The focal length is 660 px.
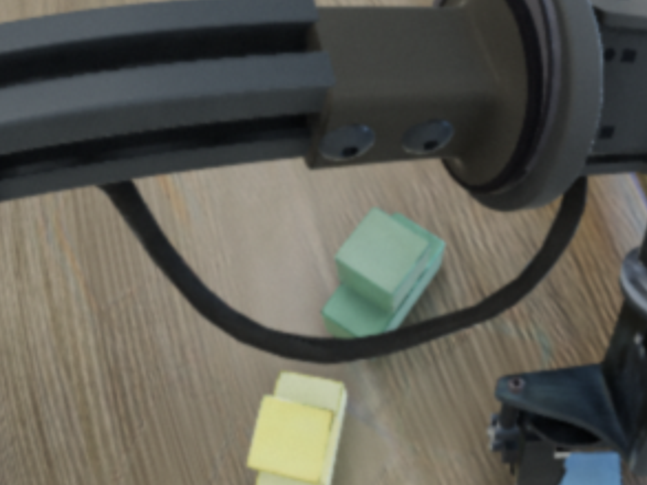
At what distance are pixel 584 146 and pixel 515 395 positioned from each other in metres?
0.119

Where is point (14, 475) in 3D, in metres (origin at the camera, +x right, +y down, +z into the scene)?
(-0.165, 0.112, 0.307)

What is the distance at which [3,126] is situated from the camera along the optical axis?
8.3cm

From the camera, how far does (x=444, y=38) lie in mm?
104

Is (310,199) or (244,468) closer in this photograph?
(244,468)

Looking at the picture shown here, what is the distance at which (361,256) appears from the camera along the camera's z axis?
0.271m

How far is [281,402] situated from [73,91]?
0.184 meters

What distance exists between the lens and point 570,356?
0.306 m

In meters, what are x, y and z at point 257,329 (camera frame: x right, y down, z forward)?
(-0.014, 0.018, 0.138)

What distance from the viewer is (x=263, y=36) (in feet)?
0.336

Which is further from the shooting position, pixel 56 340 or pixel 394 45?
pixel 56 340

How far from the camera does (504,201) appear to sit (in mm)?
116

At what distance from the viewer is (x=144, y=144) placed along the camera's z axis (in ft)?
0.337

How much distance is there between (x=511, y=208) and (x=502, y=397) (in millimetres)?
102

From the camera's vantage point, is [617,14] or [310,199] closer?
[617,14]

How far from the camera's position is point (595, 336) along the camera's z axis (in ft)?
1.012

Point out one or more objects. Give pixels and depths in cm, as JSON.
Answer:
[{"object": "green block", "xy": [385, 281], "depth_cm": 26.7}, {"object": "yellow cube", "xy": [277, 453], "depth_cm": 24.4}]

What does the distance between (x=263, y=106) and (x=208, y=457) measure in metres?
0.244
